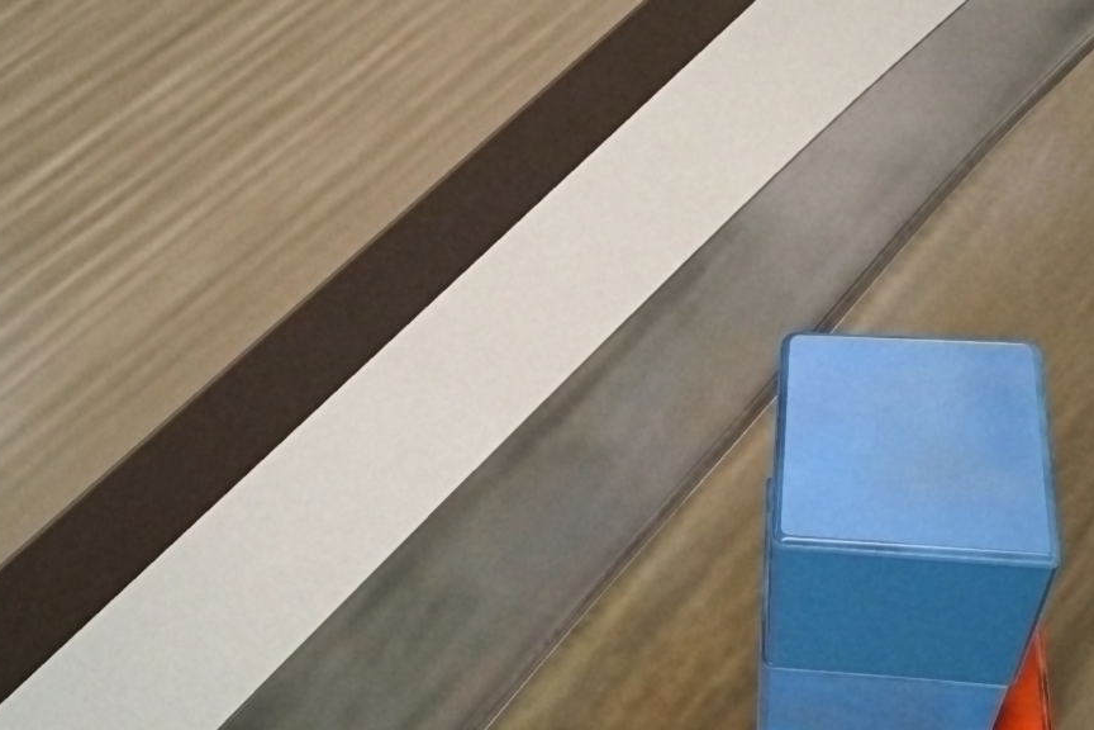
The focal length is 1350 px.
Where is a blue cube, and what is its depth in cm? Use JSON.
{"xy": [942, 549], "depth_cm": 13.9}
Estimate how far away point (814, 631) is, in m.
0.156
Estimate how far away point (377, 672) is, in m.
0.243
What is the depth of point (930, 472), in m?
0.145
